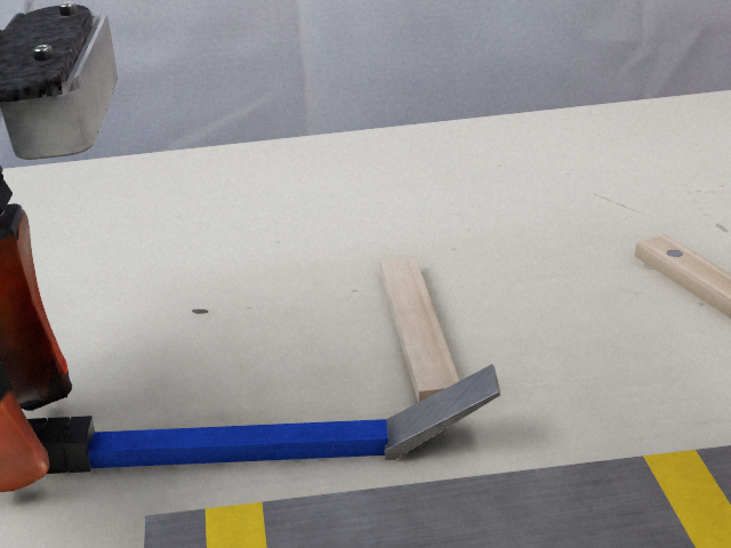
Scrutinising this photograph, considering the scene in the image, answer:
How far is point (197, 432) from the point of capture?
43.0cm

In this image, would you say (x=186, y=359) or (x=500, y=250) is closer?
(x=186, y=359)

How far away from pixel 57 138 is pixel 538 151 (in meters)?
0.376

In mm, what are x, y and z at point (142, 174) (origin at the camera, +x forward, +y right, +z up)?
(658, -126, 57)

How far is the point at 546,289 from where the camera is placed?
1.739 ft

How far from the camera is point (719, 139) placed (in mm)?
674

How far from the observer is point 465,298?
0.525m

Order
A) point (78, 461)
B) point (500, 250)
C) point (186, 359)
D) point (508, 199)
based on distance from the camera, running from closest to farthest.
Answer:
1. point (78, 461)
2. point (186, 359)
3. point (500, 250)
4. point (508, 199)

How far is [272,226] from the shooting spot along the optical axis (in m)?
0.595

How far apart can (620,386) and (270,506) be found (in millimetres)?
164

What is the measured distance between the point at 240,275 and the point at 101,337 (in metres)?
0.076

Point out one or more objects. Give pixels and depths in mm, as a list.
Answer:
- plain wooden stick (435, 375): 460 mm

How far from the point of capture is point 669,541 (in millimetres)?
348

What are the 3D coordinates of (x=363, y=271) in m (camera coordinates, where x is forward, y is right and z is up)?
(0.551, -0.001, 0.001)

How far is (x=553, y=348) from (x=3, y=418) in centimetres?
22.4

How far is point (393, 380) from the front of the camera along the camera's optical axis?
0.470 metres

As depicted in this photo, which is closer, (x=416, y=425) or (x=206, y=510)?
(x=206, y=510)

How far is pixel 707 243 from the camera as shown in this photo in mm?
563
